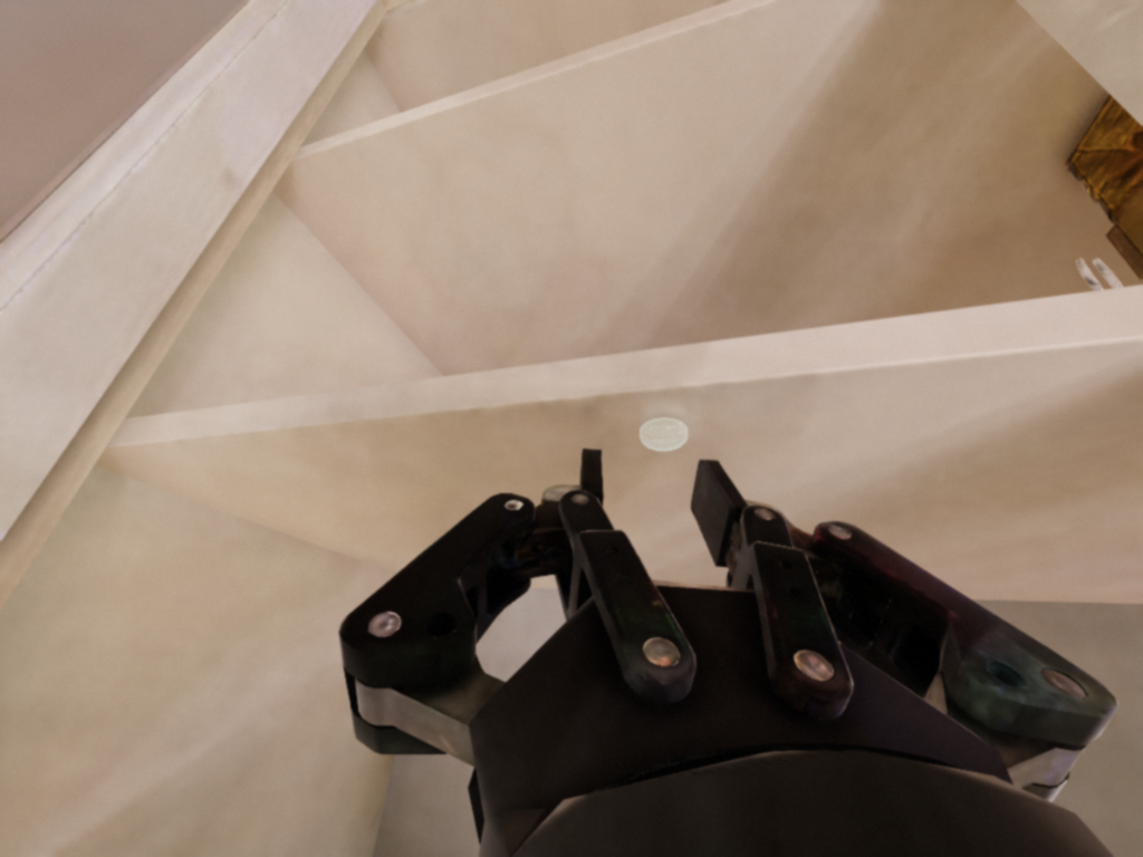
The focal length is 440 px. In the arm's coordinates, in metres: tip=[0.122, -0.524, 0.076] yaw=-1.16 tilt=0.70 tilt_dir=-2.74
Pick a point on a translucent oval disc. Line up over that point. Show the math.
Translucent oval disc: pixel (665, 429)
Going straight down, the gripper lands at: (645, 441)
Gap right in the picture ≈ 0.006 m
Gap up in the picture ≈ 0.009 m
Picture right, in the arm's axes = (cos(yaw), sin(yaw)) = (cos(-1.16), sin(-1.16)) = (0.399, -0.917)
Picture up, in the arm's axes = (-sin(yaw), cos(yaw)) = (0.917, 0.399)
Move = gap right × picture right + gap up × picture up = 0.006 × (0.399, -0.917) + 0.009 × (0.917, 0.399) = (0.011, -0.002) m
New position = tip + move = (0.122, -0.524) + (0.011, -0.002) = (0.133, -0.526) m
Length of the move = √(0.011² + (-0.002)²) = 0.011 m
Lined up before moving (within 0.02 m)? 0.011 < 0.02, so yes
